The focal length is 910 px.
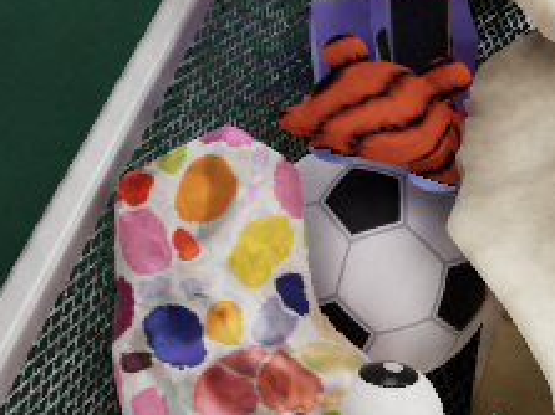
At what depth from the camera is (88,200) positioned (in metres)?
0.179

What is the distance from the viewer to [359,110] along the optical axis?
0.162 m

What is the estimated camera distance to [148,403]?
17.2cm

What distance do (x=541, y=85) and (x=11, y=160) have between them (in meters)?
0.168

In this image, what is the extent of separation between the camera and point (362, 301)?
0.191 m

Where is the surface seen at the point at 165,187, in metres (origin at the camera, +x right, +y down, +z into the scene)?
(-0.021, -0.004, 0.173)

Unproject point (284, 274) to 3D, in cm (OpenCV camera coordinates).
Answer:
(0.1, 1.4, 18.3)

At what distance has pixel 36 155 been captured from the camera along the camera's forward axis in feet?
0.936

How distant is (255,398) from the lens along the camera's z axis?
17.1 cm

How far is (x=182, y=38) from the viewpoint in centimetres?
20.3

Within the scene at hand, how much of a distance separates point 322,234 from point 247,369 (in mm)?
37

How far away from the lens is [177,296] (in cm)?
17.6

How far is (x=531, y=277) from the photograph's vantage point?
0.168m

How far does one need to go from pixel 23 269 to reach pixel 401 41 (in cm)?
9.5

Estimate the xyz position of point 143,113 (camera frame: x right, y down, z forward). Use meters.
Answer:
(-0.029, -0.020, 0.192)
